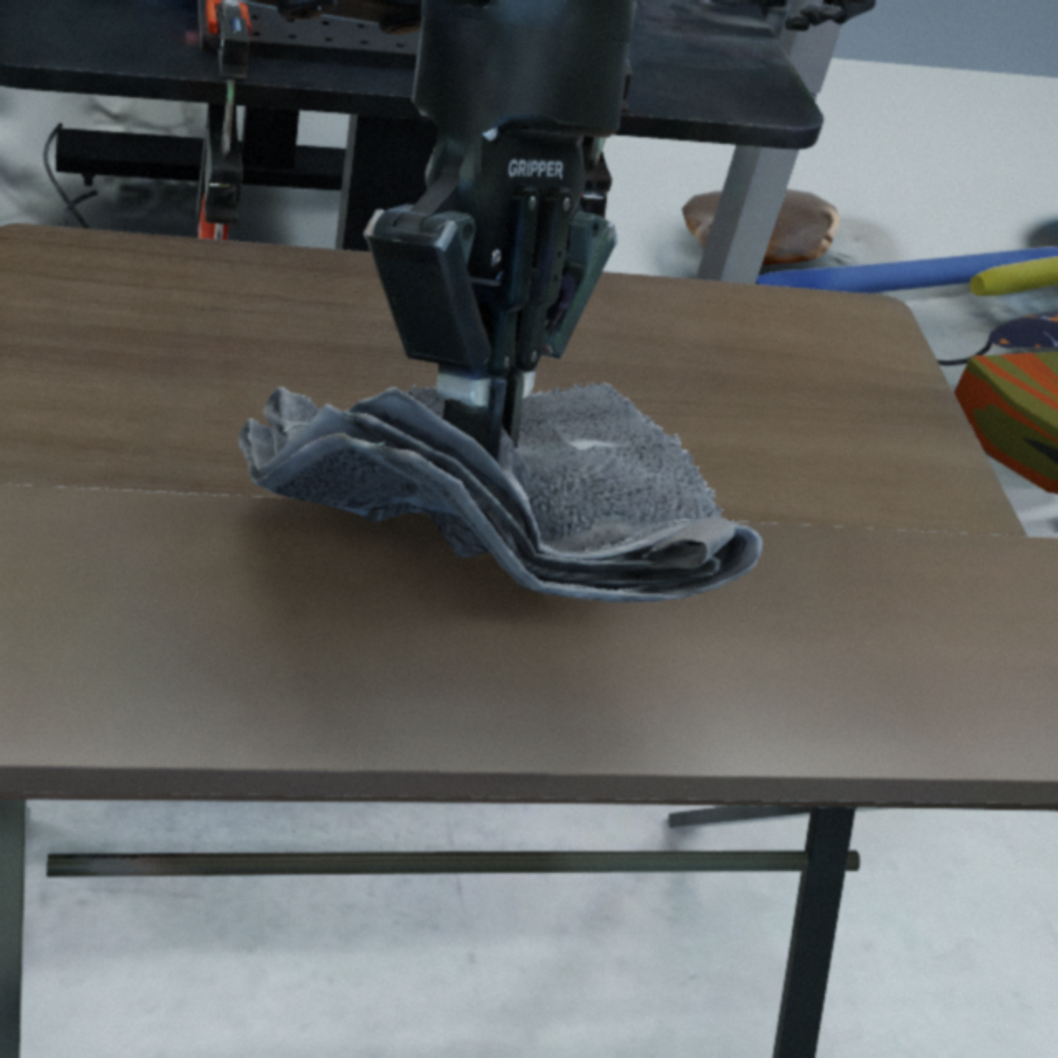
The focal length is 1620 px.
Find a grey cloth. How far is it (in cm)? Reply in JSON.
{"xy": [607, 529], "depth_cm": 60.2}
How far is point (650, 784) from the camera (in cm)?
63.0
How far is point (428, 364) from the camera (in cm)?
100.8
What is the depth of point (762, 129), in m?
1.186
